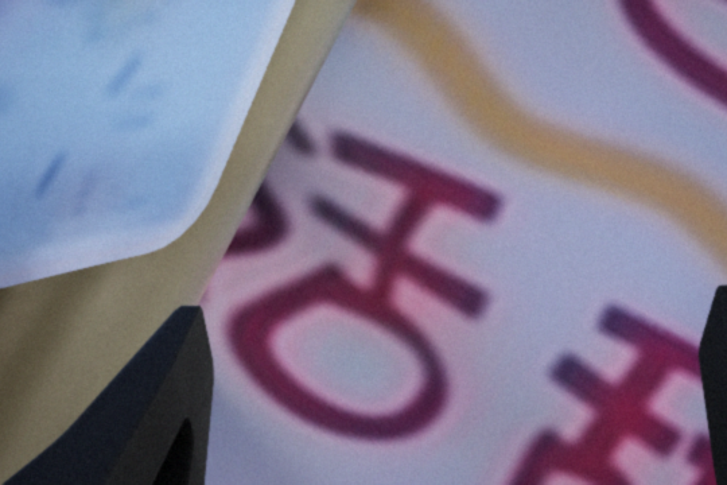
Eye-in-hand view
Q: Is the separation between the spot at (x=451, y=443) and the tool tip below 0.1 m? True or false?
A: true
Q: Identify whether the spot at (x=381, y=47) is left or right of the gripper in the image. Answer in a sentence.
A: To bring the tool in line with the spot at (x=381, y=47), nudge it left.
Q: Fingertips to the spot at (x=427, y=165), what's the distance? Round it. Answer in a sentence.
A: The Euclidean distance from the gripper fingertips to the spot at (x=427, y=165) is 0.07 m.
